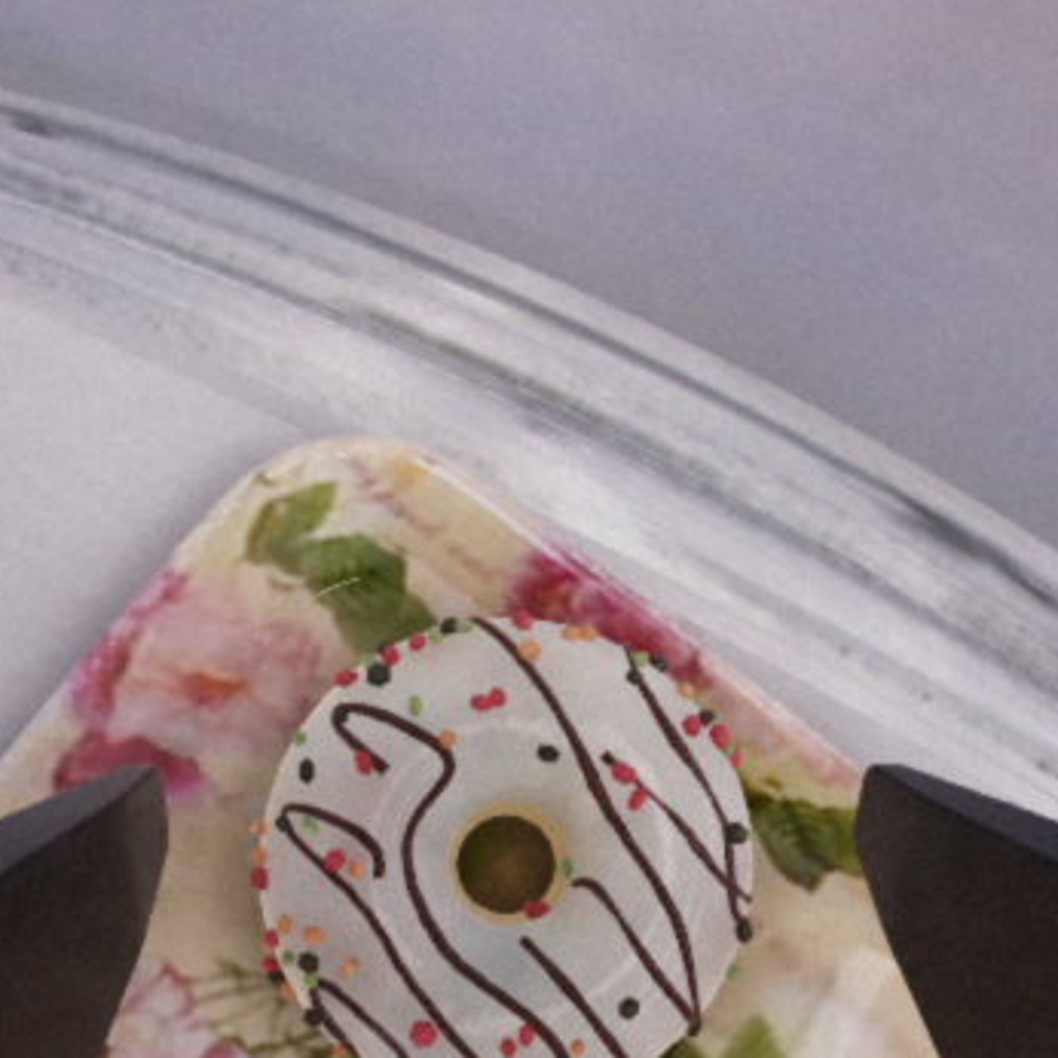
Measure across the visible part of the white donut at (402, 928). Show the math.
Actual size ≈ 6.5 cm
Opposite edges: (251, 878), (751, 856)
Size in the image = √((751 − 251)² + (878 − 856)²) = 500 px
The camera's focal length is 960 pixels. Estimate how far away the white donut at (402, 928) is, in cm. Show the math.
Depth = focal length × actual size / size in the image = 960 × 6.5 / 500 = 12.5 cm
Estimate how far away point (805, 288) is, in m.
0.186
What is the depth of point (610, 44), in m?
0.153
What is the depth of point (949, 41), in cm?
11.3
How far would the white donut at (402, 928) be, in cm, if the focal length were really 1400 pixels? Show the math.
Depth = focal length × actual size / size in the image = 1400 × 6.5 / 500 = 18.2 cm
